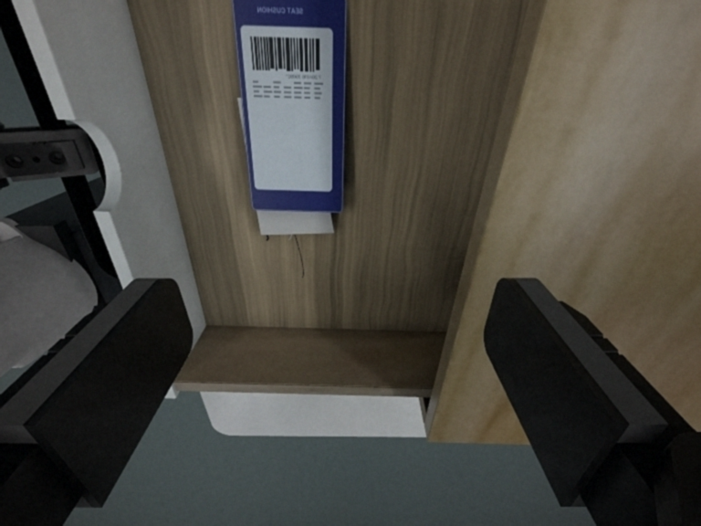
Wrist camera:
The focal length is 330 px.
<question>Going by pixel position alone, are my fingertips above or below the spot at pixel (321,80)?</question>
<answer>Below.</answer>
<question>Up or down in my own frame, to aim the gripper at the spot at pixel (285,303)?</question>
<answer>Down.</answer>
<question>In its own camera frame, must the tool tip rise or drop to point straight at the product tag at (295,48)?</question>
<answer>Up.</answer>
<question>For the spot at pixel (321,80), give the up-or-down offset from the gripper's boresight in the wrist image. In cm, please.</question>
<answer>4.4 cm up.</answer>
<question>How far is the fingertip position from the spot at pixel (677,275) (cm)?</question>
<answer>Around 16.3 cm.</answer>
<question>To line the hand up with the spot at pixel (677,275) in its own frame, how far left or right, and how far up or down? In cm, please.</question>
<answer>14.9 cm right; 2.9 cm down.</answer>
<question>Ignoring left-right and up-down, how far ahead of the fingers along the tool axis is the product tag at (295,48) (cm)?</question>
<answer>Around 13.5 cm.</answer>
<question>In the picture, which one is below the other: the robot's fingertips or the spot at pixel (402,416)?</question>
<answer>The spot at pixel (402,416).</answer>
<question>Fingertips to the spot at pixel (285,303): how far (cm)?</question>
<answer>Around 18.2 cm.</answer>
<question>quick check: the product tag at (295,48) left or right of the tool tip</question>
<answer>Left.</answer>
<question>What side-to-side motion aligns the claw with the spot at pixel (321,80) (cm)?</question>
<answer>1.2 cm left.</answer>
